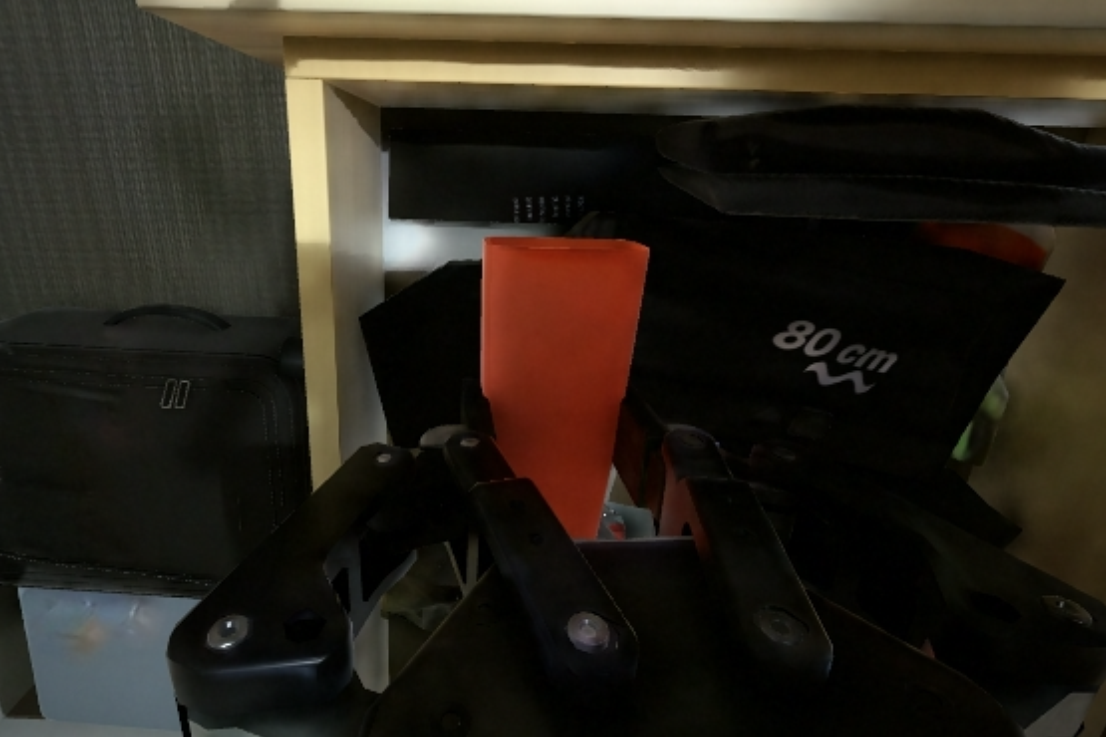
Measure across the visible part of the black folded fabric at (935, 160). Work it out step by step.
Actual size ~ 3.5 cm
Edges: (932, 220), (939, 107)
Apparent size = sqrt((939 - 932)**2 + (220 - 107)**2) = 113 px
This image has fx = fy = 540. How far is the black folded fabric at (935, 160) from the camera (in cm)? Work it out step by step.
Distance from the camera = focal length * actual size / apparent size = 540 * 3.5 / 113 = 16.7 cm
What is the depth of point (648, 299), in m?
0.211
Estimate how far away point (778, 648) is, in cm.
6.7
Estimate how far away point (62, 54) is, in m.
0.758
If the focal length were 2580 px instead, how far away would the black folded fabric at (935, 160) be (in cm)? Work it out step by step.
Distance from the camera = focal length * actual size / apparent size = 2580 * 3.5 / 113 = 79.9 cm
